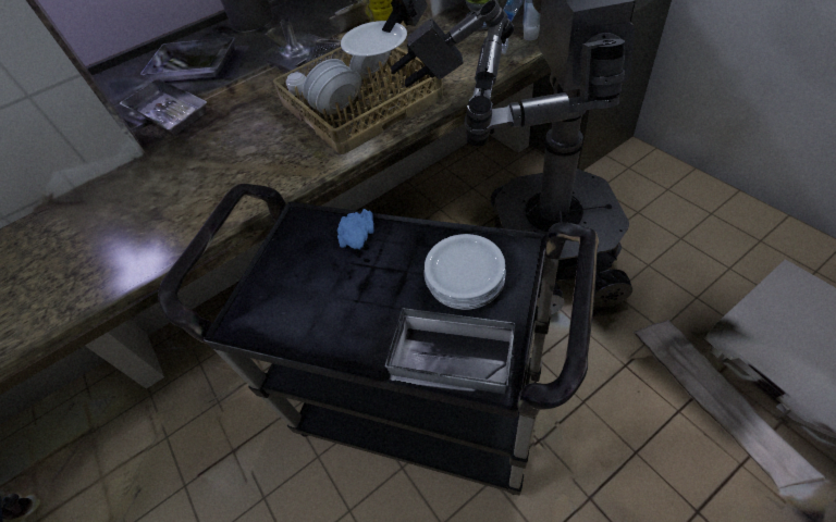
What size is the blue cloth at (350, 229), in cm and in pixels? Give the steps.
True size ~ 10.7 cm
Edges: (337, 229), (373, 229)
Size in the image = 373 - 337 = 36 px
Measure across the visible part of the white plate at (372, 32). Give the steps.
True size ~ 20.2 cm
Edges: (341, 46), (406, 30)
Size in the image = sqrt((406 - 341)**2 + (46 - 30)**2) = 67 px
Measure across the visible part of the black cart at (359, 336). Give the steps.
True size ~ 102.6 cm
Edges: (163, 312), (587, 364)
Size in the image = sqrt((587 - 163)**2 + (364 - 312)**2) = 427 px
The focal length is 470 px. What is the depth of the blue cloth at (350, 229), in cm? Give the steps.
Distance from the camera = focal length * true size / size in the image = 470 * 10.7 / 36 = 139.7 cm
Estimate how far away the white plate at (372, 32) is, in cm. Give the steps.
Distance from the camera = focal length * true size / size in the image = 470 * 20.2 / 67 = 141.7 cm
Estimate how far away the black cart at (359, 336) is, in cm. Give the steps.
Distance from the camera = focal length * true size / size in the image = 470 * 102.6 / 427 = 112.9 cm
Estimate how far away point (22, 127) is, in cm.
157.1
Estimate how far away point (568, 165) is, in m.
1.828
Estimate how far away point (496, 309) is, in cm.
119.1
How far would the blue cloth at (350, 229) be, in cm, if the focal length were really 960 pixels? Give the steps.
Distance from the camera = focal length * true size / size in the image = 960 * 10.7 / 36 = 285.3 cm
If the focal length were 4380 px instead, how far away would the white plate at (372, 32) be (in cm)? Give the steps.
Distance from the camera = focal length * true size / size in the image = 4380 * 20.2 / 67 = 1320.5 cm
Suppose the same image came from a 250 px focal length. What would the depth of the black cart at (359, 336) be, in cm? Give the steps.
Distance from the camera = focal length * true size / size in the image = 250 * 102.6 / 427 = 60.1 cm
